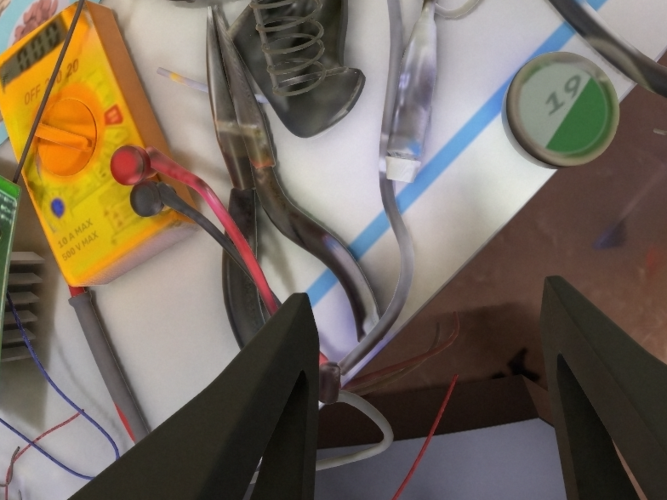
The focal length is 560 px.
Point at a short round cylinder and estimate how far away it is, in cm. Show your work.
Location: (575, 111)
Endpoints: (519, 70), (601, 152)
Size in the image = √((601 − 519)² + (152 − 70)²) = 116 px
True size ≈ 4.9 cm
Distance from the camera = focal length × true size ÷ size in the image = 560 × 4.9 ÷ 116 = 23.7 cm
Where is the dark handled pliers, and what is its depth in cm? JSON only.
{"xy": [248, 169], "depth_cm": 25.2}
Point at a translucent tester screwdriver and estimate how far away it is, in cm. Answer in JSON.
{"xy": [417, 92], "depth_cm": 23.8}
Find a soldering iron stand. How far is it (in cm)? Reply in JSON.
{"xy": [312, 5], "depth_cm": 24.4}
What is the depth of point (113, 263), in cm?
24.1
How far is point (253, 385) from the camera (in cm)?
7.2
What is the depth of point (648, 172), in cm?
101.9
